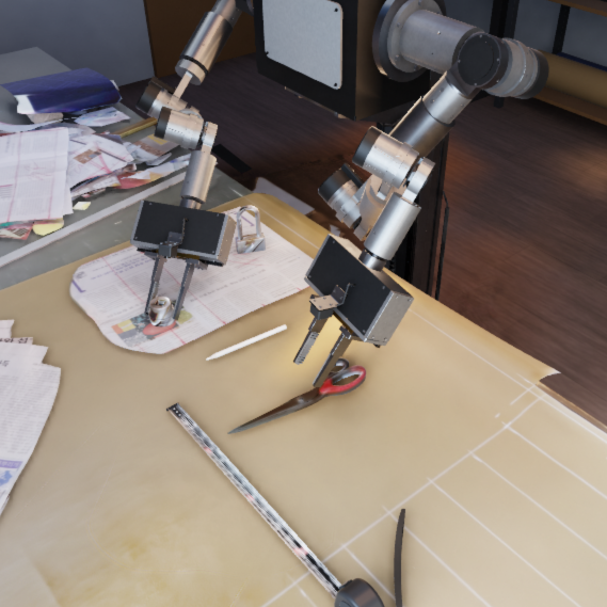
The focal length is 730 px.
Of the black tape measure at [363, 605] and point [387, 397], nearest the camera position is the black tape measure at [363, 605].
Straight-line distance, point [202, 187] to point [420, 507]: 63.9 centimeters.
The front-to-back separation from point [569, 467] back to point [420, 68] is 25.5 centimeters.
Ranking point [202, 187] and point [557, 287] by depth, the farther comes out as point [557, 287].
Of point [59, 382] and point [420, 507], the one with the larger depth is point [59, 382].
